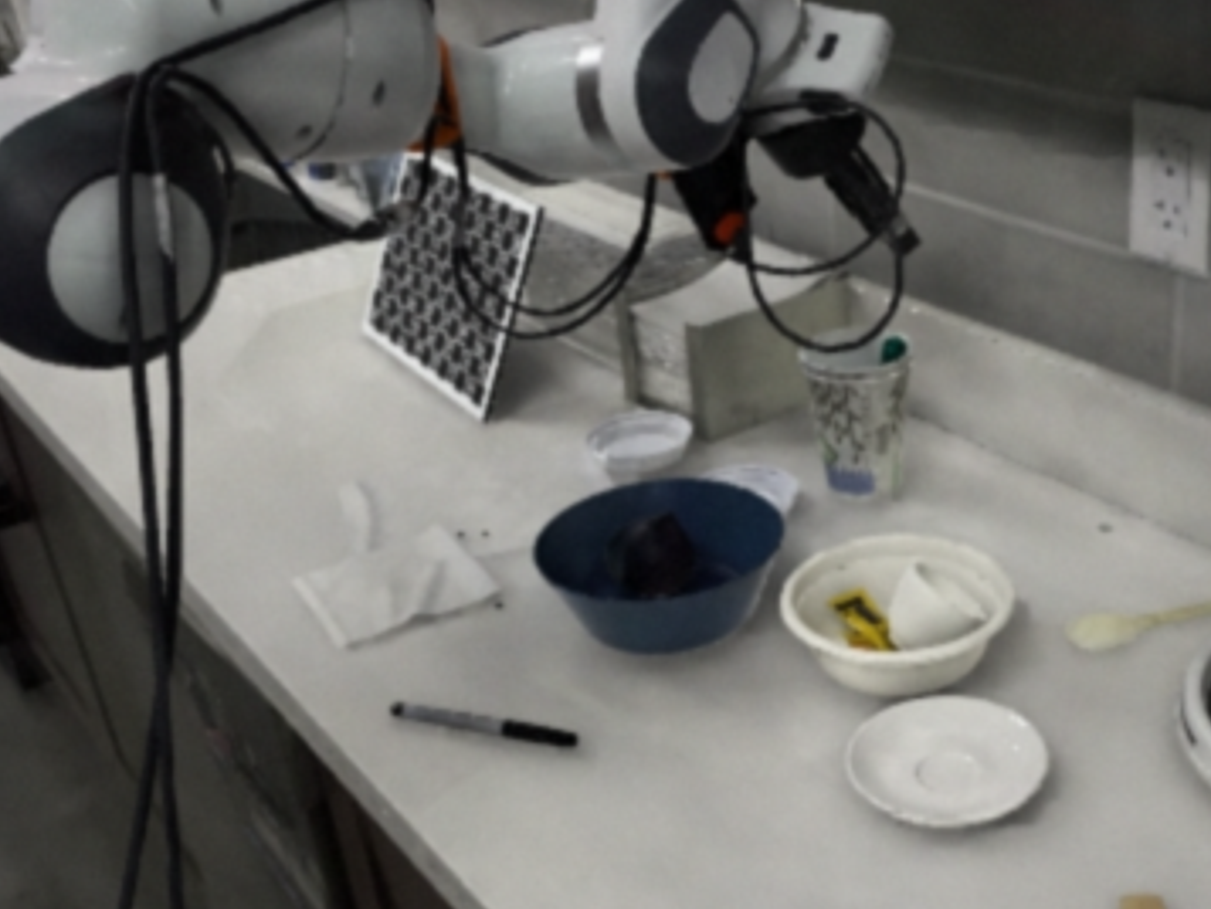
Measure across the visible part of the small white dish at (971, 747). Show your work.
Actual size ≈ 12.1 cm
Edge pixels: (845, 761), (1048, 761)
Size in pixels = 1048 - 845 = 203 px
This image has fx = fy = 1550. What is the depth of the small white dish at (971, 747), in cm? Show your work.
Depth = focal length · actual size / size in pixels = 1550 · 12.1 / 203 = 92.4 cm
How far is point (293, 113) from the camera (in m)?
0.71
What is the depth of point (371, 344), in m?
1.63
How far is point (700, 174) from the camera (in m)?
1.03
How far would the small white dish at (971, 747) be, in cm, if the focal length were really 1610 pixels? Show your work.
Depth = focal length · actual size / size in pixels = 1610 · 12.1 / 203 = 96.0 cm
